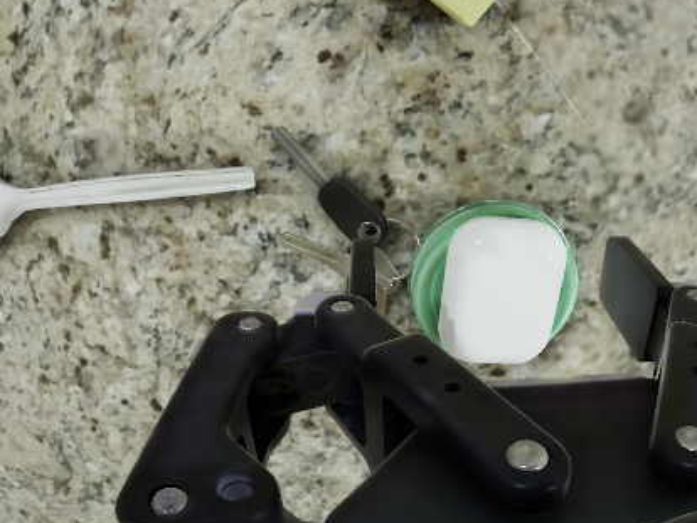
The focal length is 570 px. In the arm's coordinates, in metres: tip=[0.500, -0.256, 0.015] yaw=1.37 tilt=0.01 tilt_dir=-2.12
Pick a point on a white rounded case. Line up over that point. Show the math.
White rounded case: pixel (482, 311)
Where the gripper would land: (465, 193)
Error right in the picture: about 0.002 m
Error up in the picture: about -0.032 m
Picture right, in the arm's axes = (cos(yaw), sin(yaw)) = (cos(1.37), sin(1.37)) = (0.199, 0.980)
Picture up, in the arm's axes = (-sin(yaw), cos(yaw)) = (-0.980, 0.199)
Move = error right * picture right + error up * picture up = 0.002 * (0.199, 0.980) + (-0.032) * (-0.980, 0.199) = (0.032, -0.004) m
Goal = tip + move = (0.500, -0.256) + (0.032, -0.004) = (0.532, -0.260) m
Distance to move = sqrt(0.032^2 + (-0.004)^2) = 0.032 m
Lined up before moving (within 0.02 m)? 0.032 >= 0.02, so no
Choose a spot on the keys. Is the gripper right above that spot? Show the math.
Keys: pixel (337, 190)
Where the gripper would land: (465, 193)
Error right in the picture: about -0.051 m
Error up in the picture: about 0.005 m
Picture right, in the arm's axes = (cos(yaw), sin(yaw)) = (cos(1.37), sin(1.37)) = (0.199, 0.980)
Picture up, in the arm's axes = (-sin(yaw), cos(yaw)) = (-0.980, 0.199)
Move = error right * picture right + error up * picture up = -0.051 * (0.199, 0.980) + 0.005 * (-0.980, 0.199) = (-0.015, -0.049) m
Goal = tip + move = (0.500, -0.256) + (-0.015, -0.049) = (0.485, -0.305) m
Distance to move = sqrt((-0.015)^2 + (-0.049)^2) = 0.051 m
Lined up (within 0.02 m)? 0.051 >= 0.02, so no
